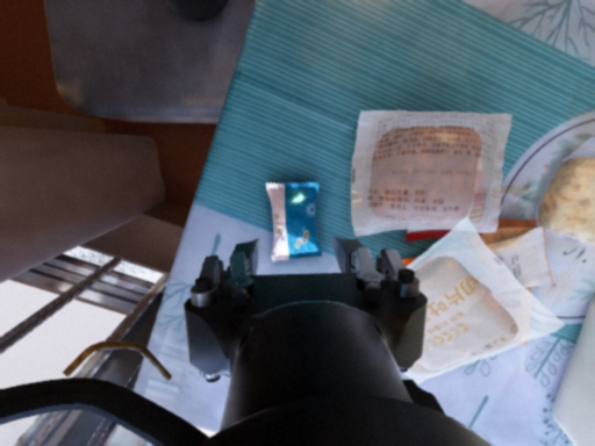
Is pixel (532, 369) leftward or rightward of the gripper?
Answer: Right
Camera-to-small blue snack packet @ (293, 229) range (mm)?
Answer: ~273 mm
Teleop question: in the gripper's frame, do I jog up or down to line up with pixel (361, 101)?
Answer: Up
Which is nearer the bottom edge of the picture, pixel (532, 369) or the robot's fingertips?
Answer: Pixel (532, 369)
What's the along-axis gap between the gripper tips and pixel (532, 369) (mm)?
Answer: ~55 mm
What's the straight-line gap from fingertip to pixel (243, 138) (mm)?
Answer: ~102 mm
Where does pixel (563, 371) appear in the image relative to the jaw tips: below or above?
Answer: Below
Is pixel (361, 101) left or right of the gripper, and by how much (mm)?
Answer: Right 58 mm
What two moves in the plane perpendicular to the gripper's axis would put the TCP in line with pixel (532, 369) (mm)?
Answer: Right 253 mm and down 163 mm
